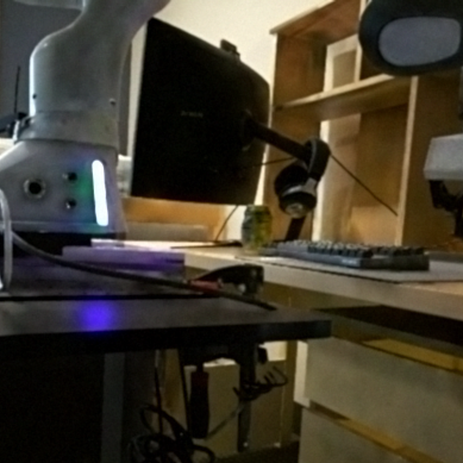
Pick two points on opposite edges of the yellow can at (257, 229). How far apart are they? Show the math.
Real span: about 7.5 cm
Edge pixels: (240, 229), (272, 229)
Apparent span = 272 - 240 = 32 px
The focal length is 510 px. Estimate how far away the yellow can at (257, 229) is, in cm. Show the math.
Depth = focal length * real span / apparent span = 510 * 7.5 / 32 = 119.5 cm
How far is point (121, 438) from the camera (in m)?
0.690
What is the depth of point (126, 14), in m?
0.604
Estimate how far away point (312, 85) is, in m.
1.867
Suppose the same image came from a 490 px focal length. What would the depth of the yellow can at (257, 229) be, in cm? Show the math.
Depth = focal length * real span / apparent span = 490 * 7.5 / 32 = 114.8 cm
